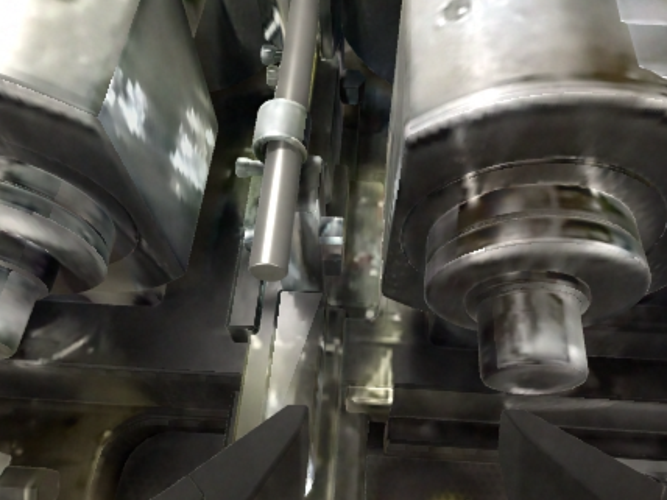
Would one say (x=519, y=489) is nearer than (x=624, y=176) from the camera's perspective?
Yes

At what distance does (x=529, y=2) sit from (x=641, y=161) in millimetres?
50

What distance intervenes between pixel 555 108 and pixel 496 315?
2.37 inches

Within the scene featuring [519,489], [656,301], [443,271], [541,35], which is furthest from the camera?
[656,301]

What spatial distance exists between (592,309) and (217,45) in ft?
0.745

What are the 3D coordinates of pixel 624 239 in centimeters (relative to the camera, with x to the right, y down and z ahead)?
(7.8, -0.3, 14.8)

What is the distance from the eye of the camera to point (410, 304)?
0.232 metres

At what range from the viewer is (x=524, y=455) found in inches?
3.49

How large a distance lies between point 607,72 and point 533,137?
2.1cm

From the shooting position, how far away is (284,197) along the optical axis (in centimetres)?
19.0

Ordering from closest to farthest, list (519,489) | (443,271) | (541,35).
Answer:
(519,489) < (541,35) < (443,271)

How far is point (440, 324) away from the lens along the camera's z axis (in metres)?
0.241

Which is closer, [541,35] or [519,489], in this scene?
[519,489]

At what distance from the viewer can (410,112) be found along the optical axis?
147mm

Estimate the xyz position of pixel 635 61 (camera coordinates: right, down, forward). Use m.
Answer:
(0.071, -0.044, 0.132)

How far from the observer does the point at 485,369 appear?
158mm

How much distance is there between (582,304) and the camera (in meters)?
0.164

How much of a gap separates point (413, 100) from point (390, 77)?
0.163 m

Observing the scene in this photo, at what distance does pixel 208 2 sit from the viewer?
0.906 ft

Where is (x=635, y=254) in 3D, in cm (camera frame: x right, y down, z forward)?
(8.1, 0.1, 14.8)

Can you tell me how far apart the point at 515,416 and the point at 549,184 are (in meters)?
0.078

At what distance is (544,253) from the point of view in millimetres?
148

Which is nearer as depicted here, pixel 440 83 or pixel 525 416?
pixel 525 416
